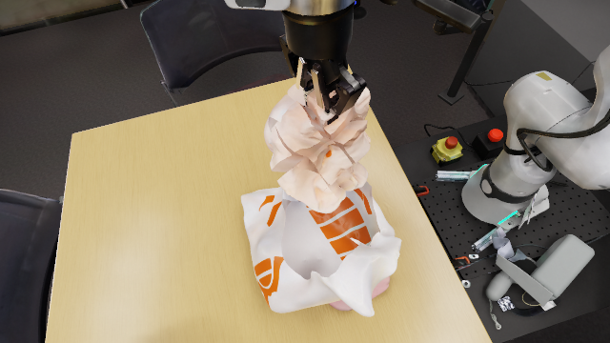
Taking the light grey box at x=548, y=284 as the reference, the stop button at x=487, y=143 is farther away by 9.1 inches.
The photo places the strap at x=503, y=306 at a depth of 30.3 inches.
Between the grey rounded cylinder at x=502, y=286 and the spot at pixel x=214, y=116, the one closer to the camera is the grey rounded cylinder at x=502, y=286.
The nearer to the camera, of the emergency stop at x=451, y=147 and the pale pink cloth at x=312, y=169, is the pale pink cloth.
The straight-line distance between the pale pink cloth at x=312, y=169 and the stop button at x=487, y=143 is 28.6 inches.
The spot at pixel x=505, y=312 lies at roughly 30.3 inches from the camera.
